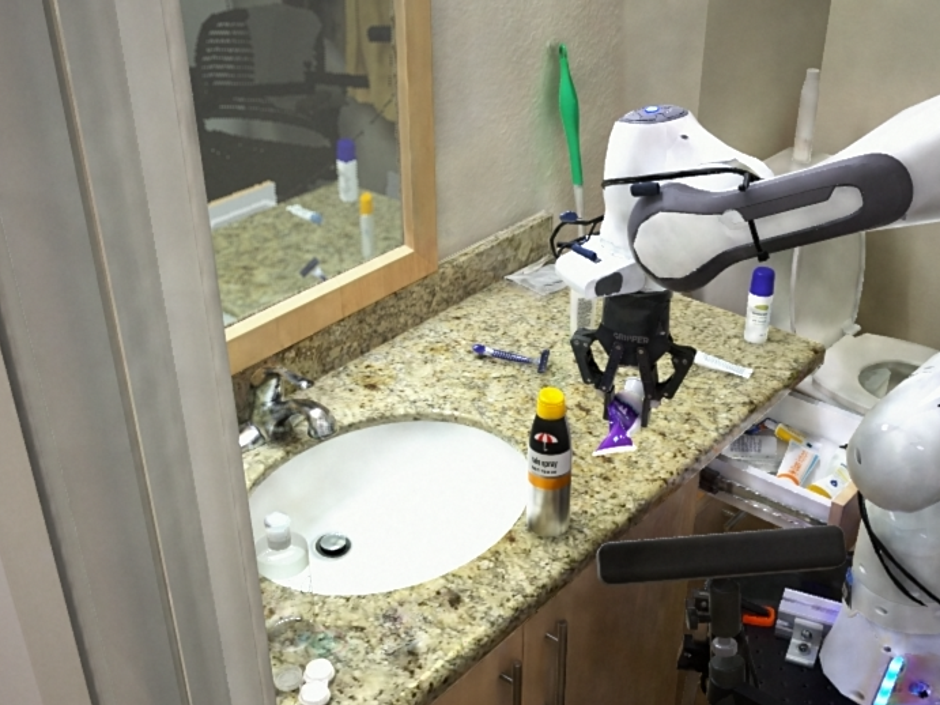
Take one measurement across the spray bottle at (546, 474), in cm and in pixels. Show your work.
Physical size ≈ 5.2 cm
Edge pixels: (527, 474), (571, 475)
Size in the image = √((571 − 527)² + (475 − 474)²) = 44 px
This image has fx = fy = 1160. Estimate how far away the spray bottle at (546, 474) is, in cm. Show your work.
Distance = focal length × physical size ÷ size in the image = 1160 × 5.2 ÷ 44 = 137.1 cm
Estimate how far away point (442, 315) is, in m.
1.944
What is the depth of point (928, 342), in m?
2.987
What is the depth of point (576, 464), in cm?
157.8
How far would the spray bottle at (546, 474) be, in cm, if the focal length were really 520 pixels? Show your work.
Distance = focal length × physical size ÷ size in the image = 520 × 5.2 ÷ 44 = 61.5 cm
